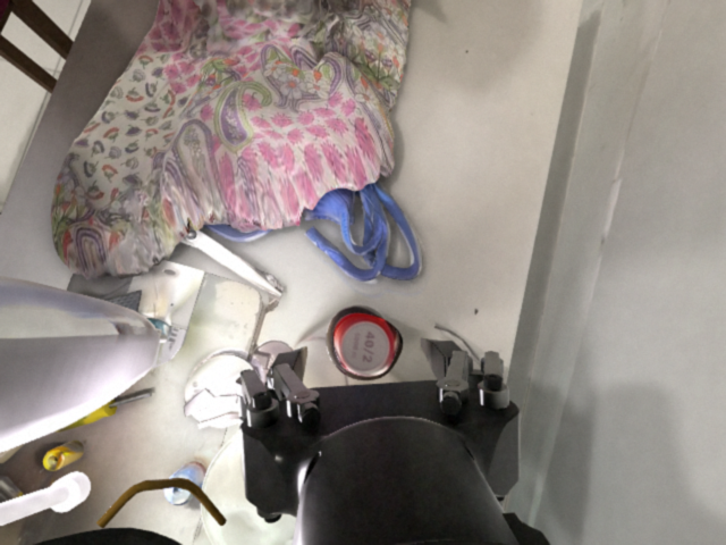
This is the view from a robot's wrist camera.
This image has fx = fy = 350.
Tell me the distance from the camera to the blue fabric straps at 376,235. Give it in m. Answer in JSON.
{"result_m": 0.32}
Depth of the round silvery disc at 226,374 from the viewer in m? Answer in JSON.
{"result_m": 0.31}
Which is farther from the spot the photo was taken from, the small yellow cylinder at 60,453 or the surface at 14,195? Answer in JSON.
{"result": "surface at 14,195"}
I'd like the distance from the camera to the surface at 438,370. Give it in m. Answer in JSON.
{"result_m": 0.19}
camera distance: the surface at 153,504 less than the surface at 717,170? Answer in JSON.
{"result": false}
